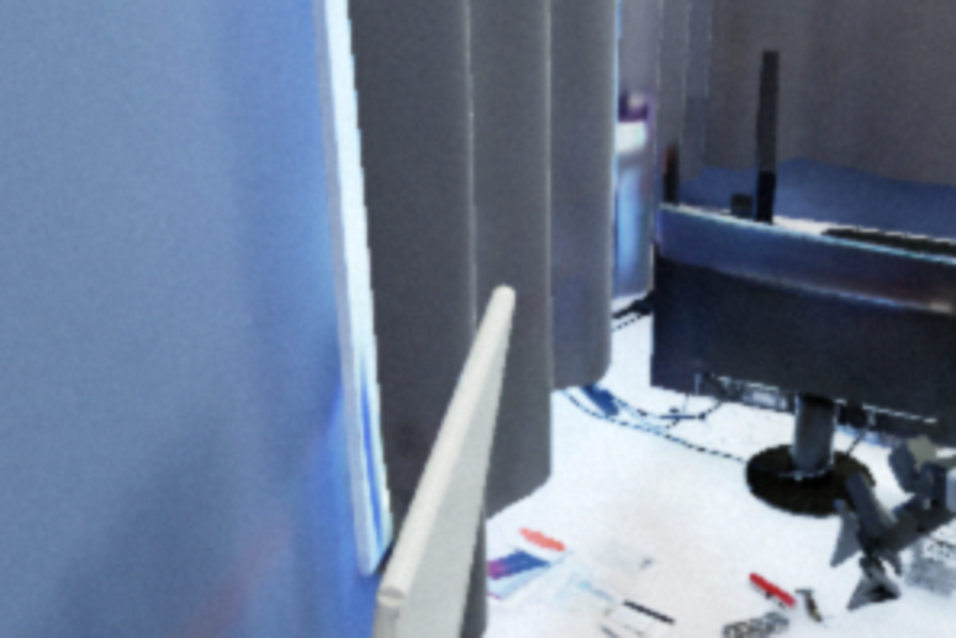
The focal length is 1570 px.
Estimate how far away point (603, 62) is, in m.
2.211
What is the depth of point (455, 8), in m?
1.499
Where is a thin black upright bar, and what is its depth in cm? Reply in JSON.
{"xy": [764, 172], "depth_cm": 250.1}
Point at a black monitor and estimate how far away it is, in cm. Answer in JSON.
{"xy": [902, 339], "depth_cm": 233.5}
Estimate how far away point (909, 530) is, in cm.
211.7
